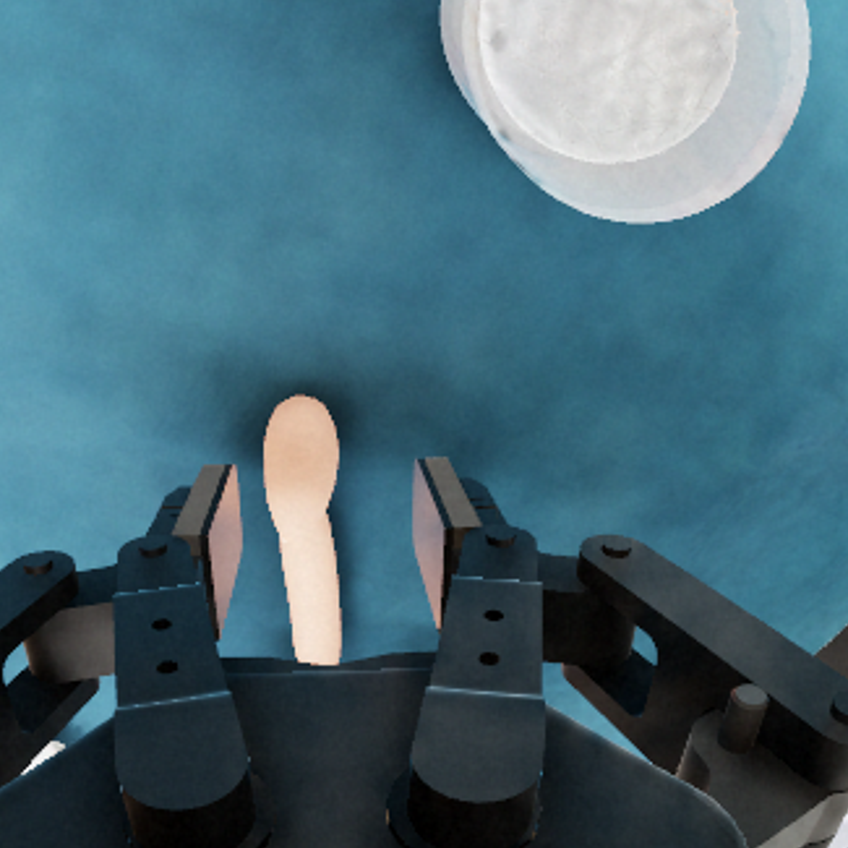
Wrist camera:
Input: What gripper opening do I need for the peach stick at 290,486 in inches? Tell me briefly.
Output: About 0.6 inches across.
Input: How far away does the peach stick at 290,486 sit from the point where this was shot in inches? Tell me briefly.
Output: About 6.8 inches from the camera.
